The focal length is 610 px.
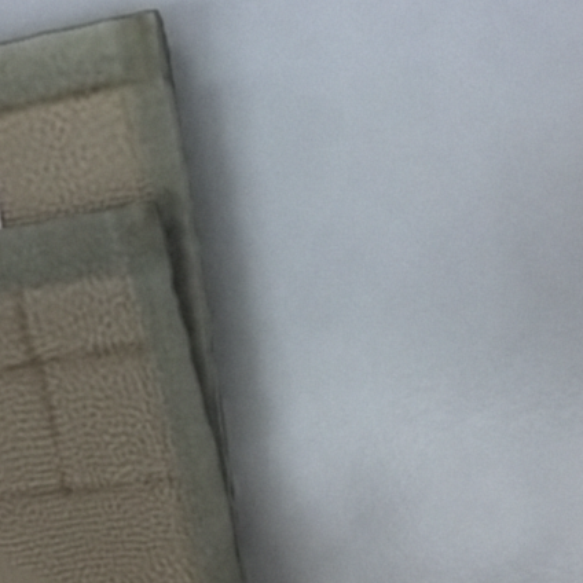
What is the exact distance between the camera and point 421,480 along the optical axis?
6.94 inches

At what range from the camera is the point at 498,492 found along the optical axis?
176 millimetres

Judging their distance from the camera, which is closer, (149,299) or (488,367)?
(149,299)

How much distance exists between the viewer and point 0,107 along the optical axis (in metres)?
0.154

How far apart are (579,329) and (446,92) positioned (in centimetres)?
7.3

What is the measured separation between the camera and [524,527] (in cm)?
17.6

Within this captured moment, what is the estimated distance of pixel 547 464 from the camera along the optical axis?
0.576ft

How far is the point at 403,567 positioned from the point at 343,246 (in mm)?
95

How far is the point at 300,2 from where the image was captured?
171mm

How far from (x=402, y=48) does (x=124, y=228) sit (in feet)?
0.288

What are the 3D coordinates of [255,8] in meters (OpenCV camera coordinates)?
(-0.010, -0.076, 0.171)

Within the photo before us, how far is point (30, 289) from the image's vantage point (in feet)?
0.501

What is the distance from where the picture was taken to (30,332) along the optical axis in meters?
0.153

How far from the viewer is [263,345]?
175mm

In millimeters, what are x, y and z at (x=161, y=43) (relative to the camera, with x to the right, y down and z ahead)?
(-32, -61, 153)

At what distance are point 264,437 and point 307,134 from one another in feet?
0.285

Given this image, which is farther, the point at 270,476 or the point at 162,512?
the point at 270,476

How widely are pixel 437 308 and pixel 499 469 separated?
0.049 meters

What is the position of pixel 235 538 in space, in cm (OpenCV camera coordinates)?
(-1.5, 6.7, 16.0)

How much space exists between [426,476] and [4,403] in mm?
119

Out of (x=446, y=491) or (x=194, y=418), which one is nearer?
(x=194, y=418)
